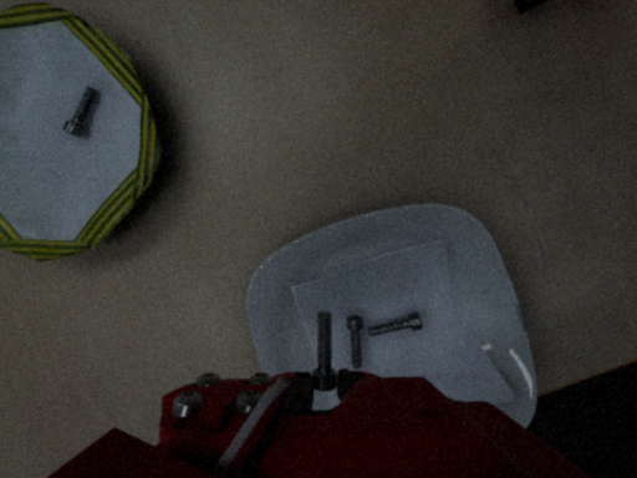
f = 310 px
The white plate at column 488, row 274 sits 0.170 m from the camera.
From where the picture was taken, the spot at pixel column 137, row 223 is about 0.212 m away.
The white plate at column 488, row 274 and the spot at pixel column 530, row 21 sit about 0.148 m from each other.
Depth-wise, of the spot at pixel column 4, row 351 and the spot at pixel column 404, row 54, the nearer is the spot at pixel column 404, row 54.
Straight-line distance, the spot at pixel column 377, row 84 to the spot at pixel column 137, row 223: 0.180 m.
